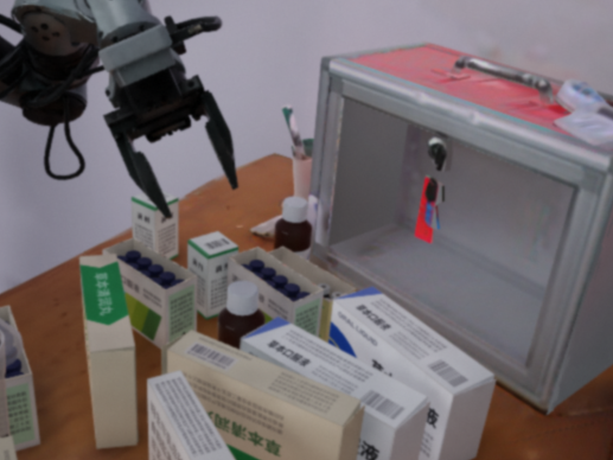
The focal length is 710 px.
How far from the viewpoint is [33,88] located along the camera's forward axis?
658 mm

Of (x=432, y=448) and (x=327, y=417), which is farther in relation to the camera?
(x=432, y=448)

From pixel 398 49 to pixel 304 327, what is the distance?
346 millimetres

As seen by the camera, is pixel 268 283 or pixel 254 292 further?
pixel 268 283

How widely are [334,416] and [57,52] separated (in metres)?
0.377

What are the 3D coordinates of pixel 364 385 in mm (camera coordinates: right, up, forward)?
(44, -118, 541)

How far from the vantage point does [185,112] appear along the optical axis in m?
0.560

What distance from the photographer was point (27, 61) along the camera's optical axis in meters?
0.652

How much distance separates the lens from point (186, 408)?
0.476 metres

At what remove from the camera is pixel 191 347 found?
539mm

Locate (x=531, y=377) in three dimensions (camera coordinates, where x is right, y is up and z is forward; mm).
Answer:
(206, -135, 659)

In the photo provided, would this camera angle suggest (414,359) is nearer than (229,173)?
No

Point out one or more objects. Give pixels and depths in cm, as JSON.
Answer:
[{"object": "red silver case", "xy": [567, 148], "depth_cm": 57.0}]

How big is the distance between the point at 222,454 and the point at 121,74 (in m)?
0.258

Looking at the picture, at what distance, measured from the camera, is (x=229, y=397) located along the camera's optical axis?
20.56 inches

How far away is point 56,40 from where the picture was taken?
57.3 cm

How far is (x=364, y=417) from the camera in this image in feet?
1.702

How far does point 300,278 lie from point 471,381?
207 millimetres
